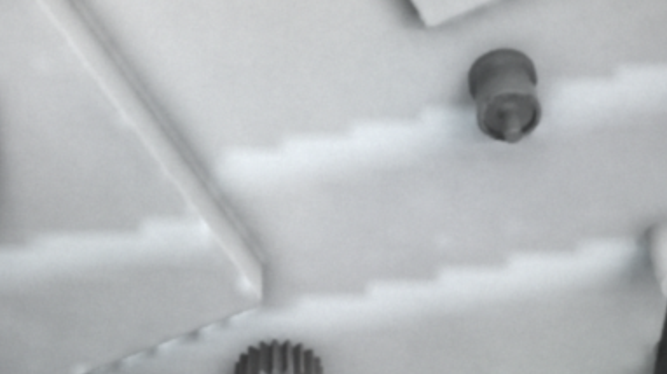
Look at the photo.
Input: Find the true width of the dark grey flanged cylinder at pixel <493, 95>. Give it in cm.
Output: 1.3
